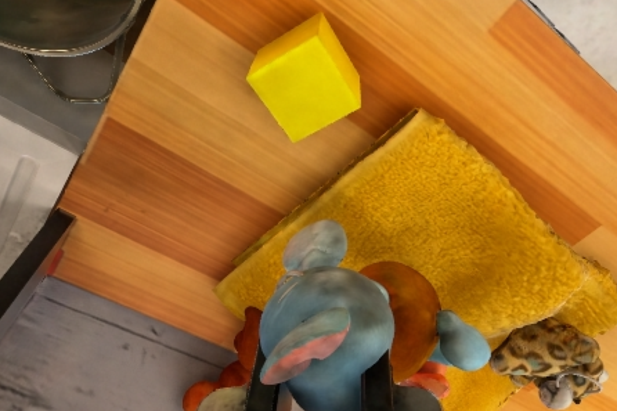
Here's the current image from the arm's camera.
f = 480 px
How far must the arm move sideways so the gripper is aligned with the yellow cube seen at column 314, row 58?
Answer: Left by 6 mm
distance gripper fingertips→the leopard print plush toy seen at column 563, row 361?
a. 242 mm
b. 148 mm
c. 56 mm
d. 91 mm
Answer: b
Tell me the along-axis distance from the gripper's tips to the yellow cube seen at column 314, row 58.
a. 196 mm
b. 64 mm
c. 37 mm
d. 112 mm
Answer: b
